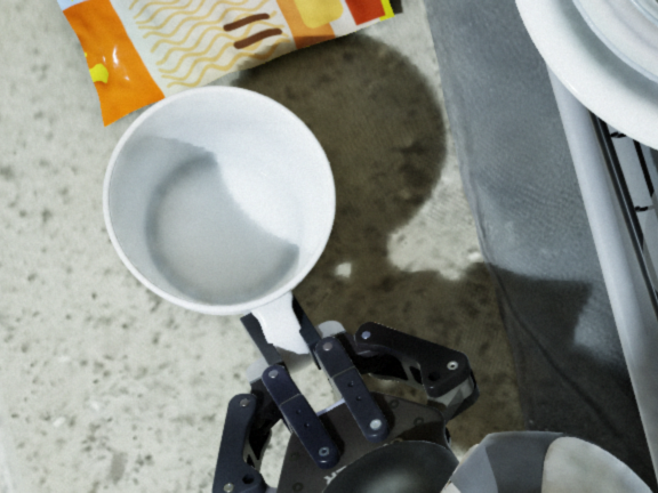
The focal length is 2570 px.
the white mug at (203, 205) distance from lens (m)	1.29
the spot at pixel (497, 243) camera range (m)	1.28
camera-to-spot at pixel (85, 124) distance (m)	1.29
the spot at pixel (599, 310) depth value (m)	1.27
the spot at pixel (615, 199) depth (from camera) (m)	1.25
